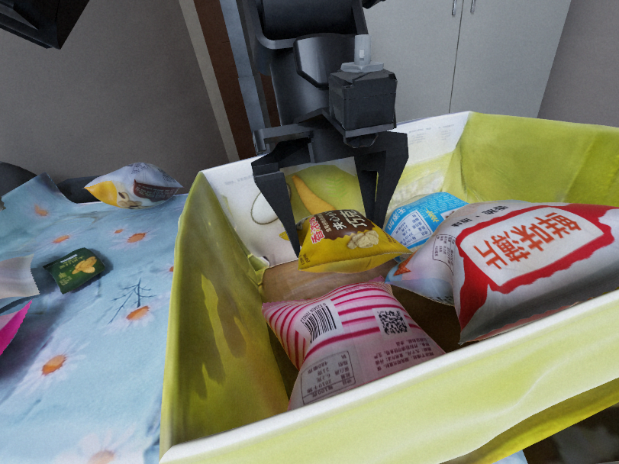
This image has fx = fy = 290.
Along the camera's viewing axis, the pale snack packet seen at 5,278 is 33.5cm out.
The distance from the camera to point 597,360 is 11.6cm.
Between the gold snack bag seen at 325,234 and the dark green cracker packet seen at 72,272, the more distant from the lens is the dark green cracker packet.
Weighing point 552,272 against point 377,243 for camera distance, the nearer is point 552,272.
